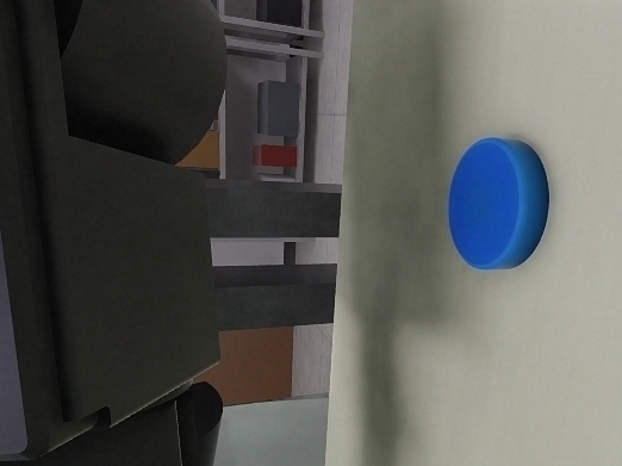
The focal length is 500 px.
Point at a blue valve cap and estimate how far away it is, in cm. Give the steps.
Location: (515, 175)
Opposite edges: (498, 137), (498, 269)
Apparent size = 269 - 137 = 132 px
Physical size ≈ 3.5 cm
Distance = focal length · physical size / apparent size = 500 · 3.5 / 132 = 13.3 cm
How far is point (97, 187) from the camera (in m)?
0.133
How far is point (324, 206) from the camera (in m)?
0.498
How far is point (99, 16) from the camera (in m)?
0.130
